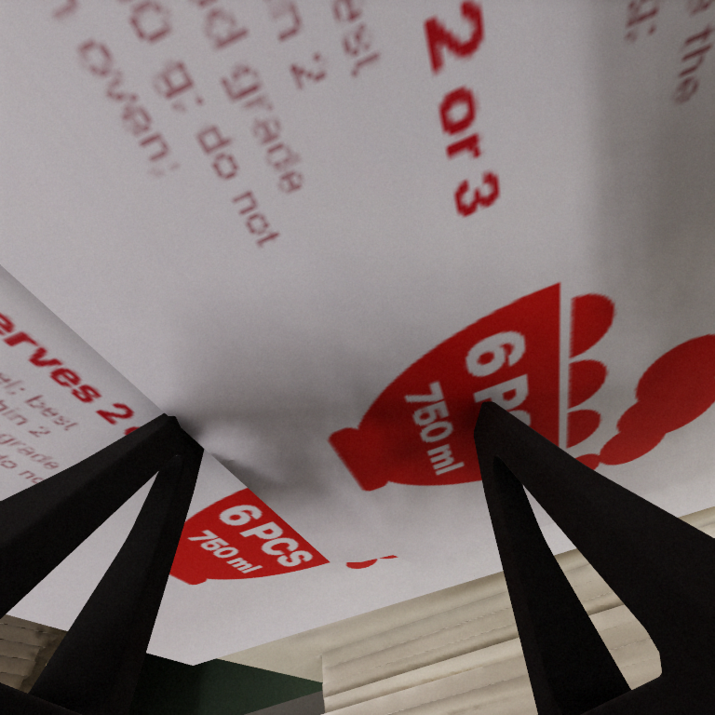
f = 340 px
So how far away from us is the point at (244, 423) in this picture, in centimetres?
9.0 cm

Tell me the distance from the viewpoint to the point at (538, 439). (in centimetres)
7.4 cm

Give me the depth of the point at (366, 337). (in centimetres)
7.9 cm

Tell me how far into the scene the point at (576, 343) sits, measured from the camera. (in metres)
0.090 m

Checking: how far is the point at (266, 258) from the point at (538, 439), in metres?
0.068 m

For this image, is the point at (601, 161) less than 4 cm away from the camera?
Nope

